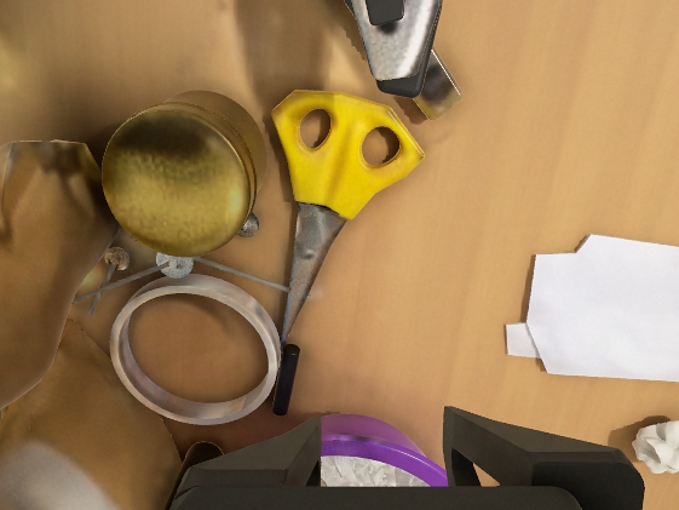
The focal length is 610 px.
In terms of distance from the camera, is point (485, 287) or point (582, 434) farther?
point (582, 434)

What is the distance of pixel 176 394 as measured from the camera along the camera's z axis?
379 mm

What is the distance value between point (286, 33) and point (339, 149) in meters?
0.059

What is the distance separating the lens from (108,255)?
0.337 m

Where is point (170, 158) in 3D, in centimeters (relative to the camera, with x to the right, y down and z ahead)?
(-7.1, -4.1, 25.7)

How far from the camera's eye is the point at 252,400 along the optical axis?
360mm

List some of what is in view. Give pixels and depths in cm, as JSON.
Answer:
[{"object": "yellow scissors", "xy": [345, 172], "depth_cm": 29.9}, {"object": "white paper sheet", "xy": [596, 333], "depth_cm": 33.3}, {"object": "purple bowl", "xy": [387, 451], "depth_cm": 30.9}, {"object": "tape roll", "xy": [245, 301], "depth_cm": 33.5}, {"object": "tissue", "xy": [672, 457], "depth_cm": 34.1}]

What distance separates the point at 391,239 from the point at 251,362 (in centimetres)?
11.5

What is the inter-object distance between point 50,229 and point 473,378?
0.238m

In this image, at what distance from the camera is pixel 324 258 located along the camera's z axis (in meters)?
0.330

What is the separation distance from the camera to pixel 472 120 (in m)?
0.292

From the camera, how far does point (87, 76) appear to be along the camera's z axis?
0.976 feet

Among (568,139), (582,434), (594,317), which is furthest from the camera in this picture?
(582,434)

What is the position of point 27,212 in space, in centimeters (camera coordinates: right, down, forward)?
(-12.6, -1.7, 24.9)

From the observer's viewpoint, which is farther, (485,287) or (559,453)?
(485,287)

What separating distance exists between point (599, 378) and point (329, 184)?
0.192m

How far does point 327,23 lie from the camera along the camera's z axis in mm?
278

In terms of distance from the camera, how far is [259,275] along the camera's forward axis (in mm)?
338
